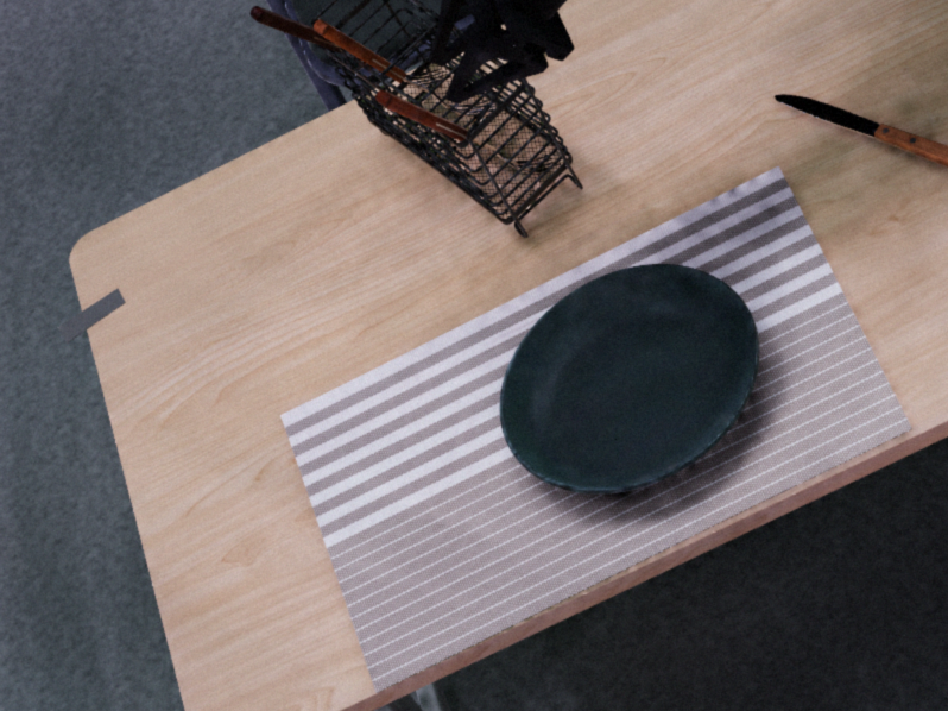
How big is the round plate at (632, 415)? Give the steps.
Actual size ≈ 21.3 cm
Edge pixels: (514, 456), (744, 302)
Size in the image = √((744 − 514)² + (456 − 302)²) = 277 px
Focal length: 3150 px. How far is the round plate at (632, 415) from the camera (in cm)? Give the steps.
Distance = focal length × actual size / size in the image = 3150 × 21.3 / 277 = 242.2 cm
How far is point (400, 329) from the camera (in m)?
2.58
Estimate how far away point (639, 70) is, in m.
2.64
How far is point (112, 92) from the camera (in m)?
3.79
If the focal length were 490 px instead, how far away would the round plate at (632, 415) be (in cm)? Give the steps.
Distance = focal length × actual size / size in the image = 490 × 21.3 / 277 = 37.7 cm
